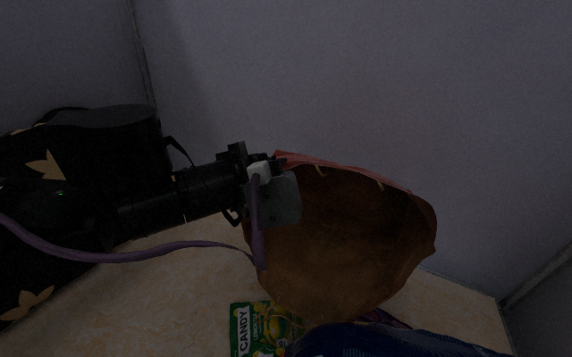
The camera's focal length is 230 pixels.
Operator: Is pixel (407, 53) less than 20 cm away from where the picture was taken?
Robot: no
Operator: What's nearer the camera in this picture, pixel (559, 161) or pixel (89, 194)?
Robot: pixel (89, 194)
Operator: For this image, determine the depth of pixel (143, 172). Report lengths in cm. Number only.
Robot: 18.3
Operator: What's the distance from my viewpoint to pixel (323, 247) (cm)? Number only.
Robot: 48.7
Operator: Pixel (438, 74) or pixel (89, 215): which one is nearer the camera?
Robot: pixel (89, 215)
